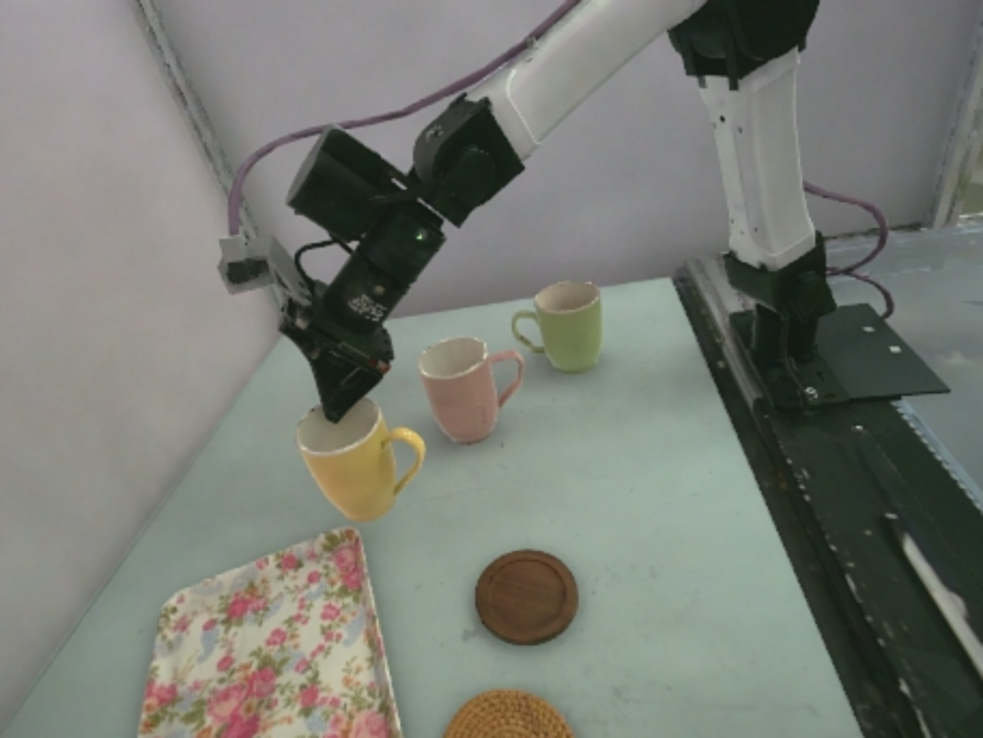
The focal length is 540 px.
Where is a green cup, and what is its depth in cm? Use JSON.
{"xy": [575, 317], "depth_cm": 66.6}
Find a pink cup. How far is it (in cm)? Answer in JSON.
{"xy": [469, 422], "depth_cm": 63.3}
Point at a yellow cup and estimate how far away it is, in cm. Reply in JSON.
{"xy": [349, 465], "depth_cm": 47.4}
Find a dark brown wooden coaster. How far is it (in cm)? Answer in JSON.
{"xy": [530, 609], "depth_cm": 46.9}
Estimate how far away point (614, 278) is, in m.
0.941
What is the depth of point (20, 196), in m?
0.587
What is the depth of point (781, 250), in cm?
52.8
